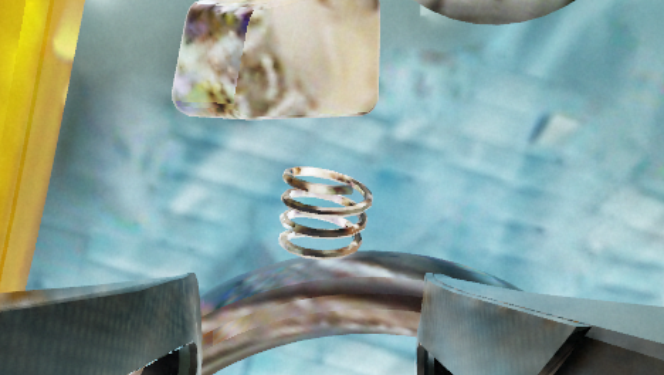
Distance of the small metal spring near (x=301, y=208) from the lens (centimetres)? Answer: 13.4 centimeters.
Distance of pixel (x=14, y=50) from the lens (centimetres)? Answer: 11.7 centimeters.
Distance of pixel (x=498, y=88) from the lens (centimetres)? Answer: 15.0 centimeters.
Distance of pixel (x=474, y=124) from the lens (centimetres)? Answer: 15.2 centimeters.
Distance of pixel (x=423, y=181) from the lens (centimetres)? Answer: 15.6 centimeters.
